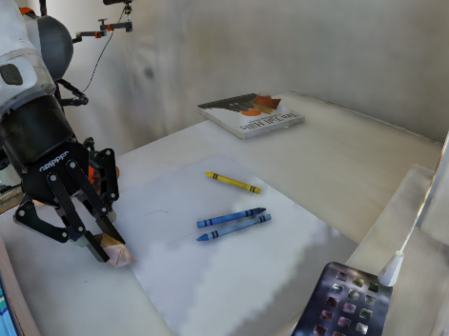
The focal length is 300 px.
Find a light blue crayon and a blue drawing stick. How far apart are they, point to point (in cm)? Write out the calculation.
Light blue crayon: at (203, 238), depth: about 32.3 cm
Blue drawing stick: at (204, 224), depth: about 34.1 cm
Difference across the image: about 1.4 cm
Depth difference = 34.1 - 32.3 = 1.8 cm
Total distance = sqrt(difference across the image^2 + depth difference^2) = sqrt(1.4^2 + 1.8^2) = 2.3 cm
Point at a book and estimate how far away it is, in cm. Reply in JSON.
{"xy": [242, 119], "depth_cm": 57.5}
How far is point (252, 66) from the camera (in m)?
0.826
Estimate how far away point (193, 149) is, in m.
0.504
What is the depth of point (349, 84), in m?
0.647
